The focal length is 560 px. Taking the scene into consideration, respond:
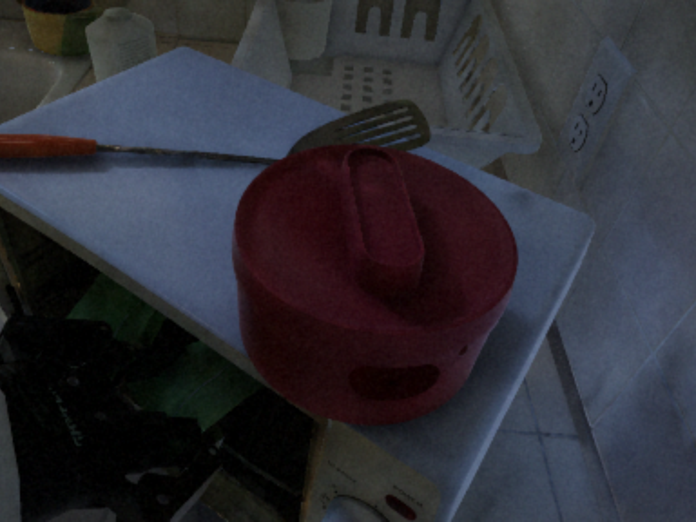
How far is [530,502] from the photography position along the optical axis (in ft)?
1.41

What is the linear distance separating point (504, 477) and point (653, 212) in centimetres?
22.8

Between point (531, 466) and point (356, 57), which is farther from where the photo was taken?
point (356, 57)

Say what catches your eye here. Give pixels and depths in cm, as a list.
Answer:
- orange handled slotted spatula (42, 149): 32.6 cm
- red container (336, 276): 21.5 cm

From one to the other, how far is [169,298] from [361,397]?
0.11 metres

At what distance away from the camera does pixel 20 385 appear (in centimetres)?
22.2

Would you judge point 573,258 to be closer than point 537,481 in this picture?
Yes

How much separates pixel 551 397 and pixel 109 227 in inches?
15.56

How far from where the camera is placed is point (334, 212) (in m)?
0.24

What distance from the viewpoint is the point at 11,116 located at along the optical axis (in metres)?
0.90

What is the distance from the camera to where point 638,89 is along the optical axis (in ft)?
1.48

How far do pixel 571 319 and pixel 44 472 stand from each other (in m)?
0.45

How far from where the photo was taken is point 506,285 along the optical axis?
0.22 meters

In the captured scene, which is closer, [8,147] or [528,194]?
[8,147]

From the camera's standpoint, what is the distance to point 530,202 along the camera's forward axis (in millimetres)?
362

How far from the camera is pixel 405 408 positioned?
23.0cm

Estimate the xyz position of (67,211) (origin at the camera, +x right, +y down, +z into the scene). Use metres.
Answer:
(-0.157, -0.028, 0.305)

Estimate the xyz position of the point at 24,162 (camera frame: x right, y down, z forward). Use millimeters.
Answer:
(-199, -61, 332)
